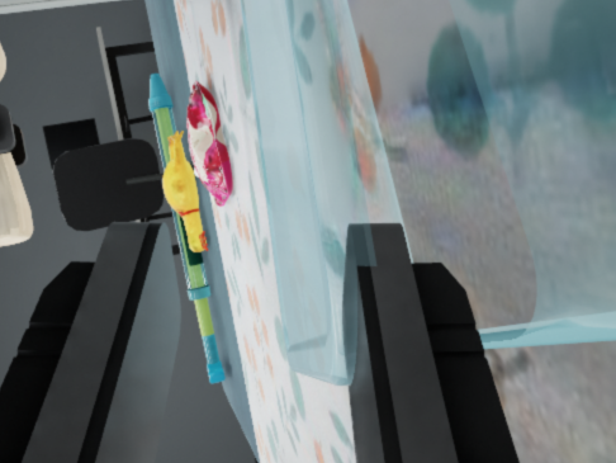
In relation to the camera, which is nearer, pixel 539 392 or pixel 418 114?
pixel 539 392

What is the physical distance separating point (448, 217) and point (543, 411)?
0.180ft

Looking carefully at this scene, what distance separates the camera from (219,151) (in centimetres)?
50.5

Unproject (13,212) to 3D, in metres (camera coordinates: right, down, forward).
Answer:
(-0.137, -0.009, 0.301)

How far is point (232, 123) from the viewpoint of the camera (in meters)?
0.468

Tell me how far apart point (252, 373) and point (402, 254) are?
1.892 ft

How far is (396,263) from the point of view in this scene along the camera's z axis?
79mm

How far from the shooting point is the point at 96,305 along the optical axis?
0.073 metres

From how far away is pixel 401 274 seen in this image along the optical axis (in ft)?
0.254

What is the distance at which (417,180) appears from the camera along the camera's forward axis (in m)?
0.194

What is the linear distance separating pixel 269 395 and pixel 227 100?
9.96 inches

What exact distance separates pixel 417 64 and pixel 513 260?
61 mm

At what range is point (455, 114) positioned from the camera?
16.5cm

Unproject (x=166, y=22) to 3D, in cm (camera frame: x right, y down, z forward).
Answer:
(-16.7, -24.7, 76.4)

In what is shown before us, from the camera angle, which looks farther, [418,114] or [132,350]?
[418,114]

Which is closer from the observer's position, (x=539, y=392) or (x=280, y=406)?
(x=539, y=392)

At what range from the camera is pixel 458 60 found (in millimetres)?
158

